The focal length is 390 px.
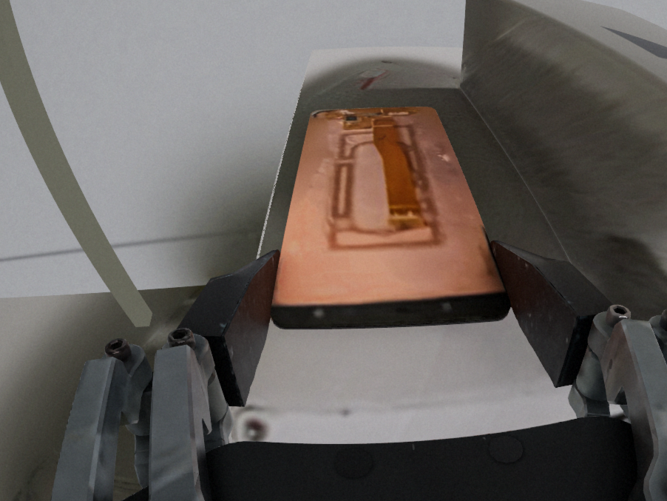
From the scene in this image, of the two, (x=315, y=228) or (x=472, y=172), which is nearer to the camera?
(x=315, y=228)

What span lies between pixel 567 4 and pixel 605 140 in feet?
0.418

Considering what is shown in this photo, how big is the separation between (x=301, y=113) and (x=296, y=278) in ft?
0.493

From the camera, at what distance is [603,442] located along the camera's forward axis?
39 mm

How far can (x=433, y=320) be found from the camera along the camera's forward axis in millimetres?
108

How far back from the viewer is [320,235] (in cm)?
13.7

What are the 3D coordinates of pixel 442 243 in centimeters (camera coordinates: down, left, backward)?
(-0.2, -3.7, -13.0)

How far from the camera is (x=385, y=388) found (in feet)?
0.346

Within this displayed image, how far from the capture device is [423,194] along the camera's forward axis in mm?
151

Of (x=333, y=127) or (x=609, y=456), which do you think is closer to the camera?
(x=609, y=456)

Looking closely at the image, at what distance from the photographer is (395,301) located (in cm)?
11.3

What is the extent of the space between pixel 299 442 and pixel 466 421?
0.154ft

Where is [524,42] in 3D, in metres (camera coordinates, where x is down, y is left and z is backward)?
(-0.091, -0.083, -0.139)

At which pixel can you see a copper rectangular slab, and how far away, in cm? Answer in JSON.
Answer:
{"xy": [376, 267], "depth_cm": 12.4}

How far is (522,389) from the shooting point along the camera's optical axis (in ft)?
0.326

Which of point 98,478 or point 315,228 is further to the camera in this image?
point 315,228

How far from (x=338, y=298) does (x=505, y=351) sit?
0.179 ft

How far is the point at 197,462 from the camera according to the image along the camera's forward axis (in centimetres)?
3.8
